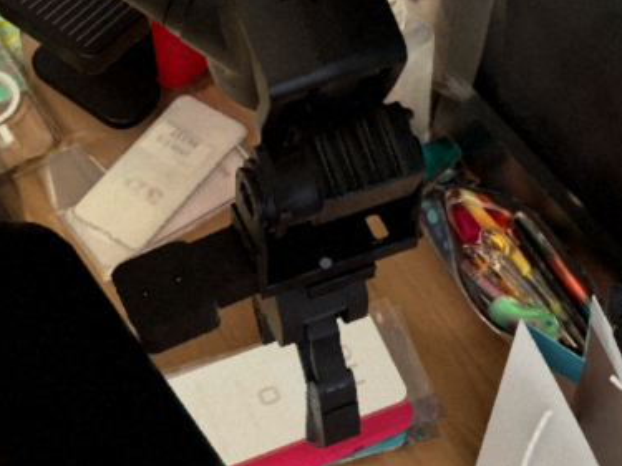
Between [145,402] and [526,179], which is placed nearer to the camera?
[145,402]

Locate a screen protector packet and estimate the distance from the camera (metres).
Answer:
(138,206), 1.254 metres

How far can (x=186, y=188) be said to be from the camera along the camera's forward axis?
4.142 feet

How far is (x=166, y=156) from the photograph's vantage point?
50.37 inches

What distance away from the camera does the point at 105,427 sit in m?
0.48

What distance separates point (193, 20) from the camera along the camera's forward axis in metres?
0.90

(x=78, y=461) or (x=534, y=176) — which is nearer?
(x=78, y=461)

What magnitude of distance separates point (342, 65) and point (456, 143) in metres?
0.44

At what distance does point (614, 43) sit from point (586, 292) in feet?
0.65

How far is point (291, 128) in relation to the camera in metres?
0.89

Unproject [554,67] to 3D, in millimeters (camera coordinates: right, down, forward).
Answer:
(169, -115, 1151)

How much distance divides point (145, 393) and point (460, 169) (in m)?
0.78

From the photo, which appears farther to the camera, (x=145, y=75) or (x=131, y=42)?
(x=145, y=75)

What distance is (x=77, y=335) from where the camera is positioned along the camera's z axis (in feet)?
1.68

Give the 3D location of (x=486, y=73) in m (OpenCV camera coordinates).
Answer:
(0.132, -0.119, 1.248)

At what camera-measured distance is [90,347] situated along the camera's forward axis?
510mm

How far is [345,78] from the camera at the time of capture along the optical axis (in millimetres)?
847

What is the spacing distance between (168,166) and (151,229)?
0.191ft
